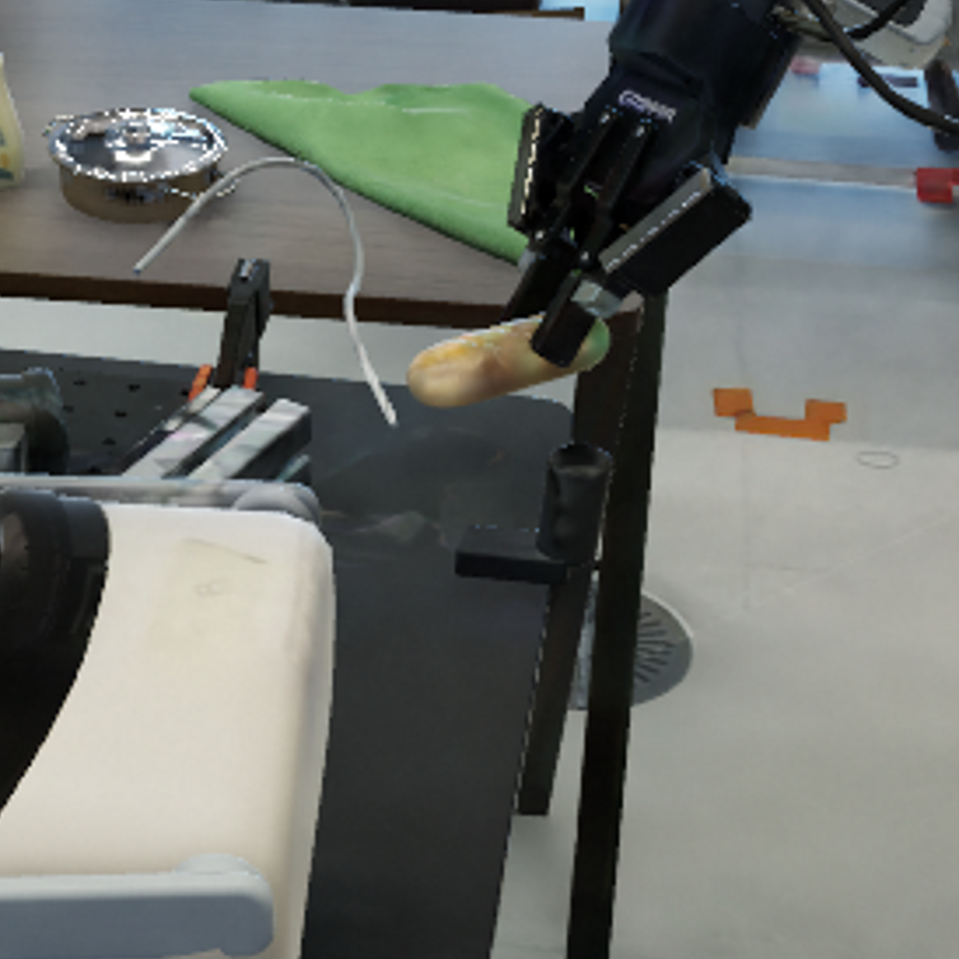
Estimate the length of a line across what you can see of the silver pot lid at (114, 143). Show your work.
Physical size: about 9.7 cm
Endpoints: (49, 143), (224, 143)
Apparent size = 224 - 49 = 175 px
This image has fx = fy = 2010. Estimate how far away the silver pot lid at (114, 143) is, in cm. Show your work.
Distance = focal length * physical size / apparent size = 2010 * 9.7 / 175 = 111.4 cm
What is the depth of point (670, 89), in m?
0.858
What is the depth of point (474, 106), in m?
1.227
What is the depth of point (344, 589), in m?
0.836
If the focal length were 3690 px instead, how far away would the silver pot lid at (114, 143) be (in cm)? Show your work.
Distance = focal length * physical size / apparent size = 3690 * 9.7 / 175 = 204.5 cm
